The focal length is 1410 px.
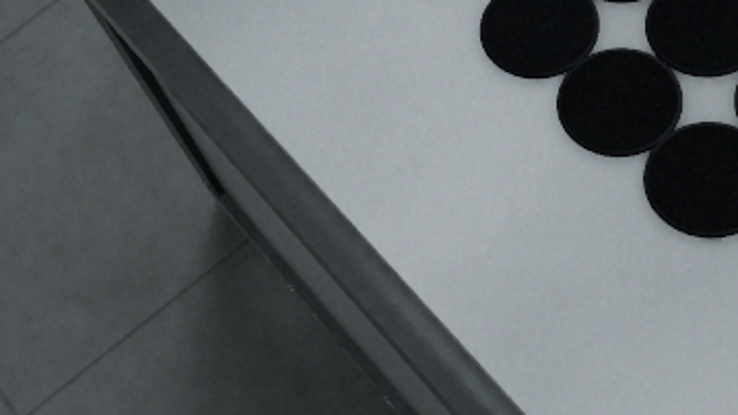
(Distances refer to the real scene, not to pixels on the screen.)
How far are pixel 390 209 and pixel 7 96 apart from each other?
123.2 cm

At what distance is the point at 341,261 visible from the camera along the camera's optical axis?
1305 mm

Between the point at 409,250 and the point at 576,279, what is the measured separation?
151 mm

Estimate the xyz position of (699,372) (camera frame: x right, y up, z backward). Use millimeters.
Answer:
(274, -136, -1184)

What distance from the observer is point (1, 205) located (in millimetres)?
2252

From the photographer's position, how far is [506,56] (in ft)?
4.394

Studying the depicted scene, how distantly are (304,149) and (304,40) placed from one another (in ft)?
0.402

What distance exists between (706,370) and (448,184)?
0.282 m

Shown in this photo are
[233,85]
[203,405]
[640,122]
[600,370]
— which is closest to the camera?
[600,370]

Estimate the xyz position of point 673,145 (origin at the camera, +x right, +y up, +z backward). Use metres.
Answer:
(0.271, 0.055, -1.270)

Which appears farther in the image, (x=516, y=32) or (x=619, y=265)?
(x=516, y=32)

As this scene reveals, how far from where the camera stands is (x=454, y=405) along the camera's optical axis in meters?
1.227

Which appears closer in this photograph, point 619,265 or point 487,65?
point 619,265

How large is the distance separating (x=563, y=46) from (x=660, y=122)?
0.121m

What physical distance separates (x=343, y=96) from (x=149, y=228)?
89.7 centimetres

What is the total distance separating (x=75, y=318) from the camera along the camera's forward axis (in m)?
2.141

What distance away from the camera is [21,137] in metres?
2.301

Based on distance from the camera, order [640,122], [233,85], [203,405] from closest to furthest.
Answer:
[640,122] < [233,85] < [203,405]

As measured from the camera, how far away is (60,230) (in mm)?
2213

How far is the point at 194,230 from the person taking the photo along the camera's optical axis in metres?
2.171

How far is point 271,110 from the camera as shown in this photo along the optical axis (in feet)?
4.480

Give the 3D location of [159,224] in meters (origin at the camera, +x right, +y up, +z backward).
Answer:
(-0.325, -0.026, -2.186)

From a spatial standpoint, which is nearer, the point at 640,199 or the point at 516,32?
the point at 640,199
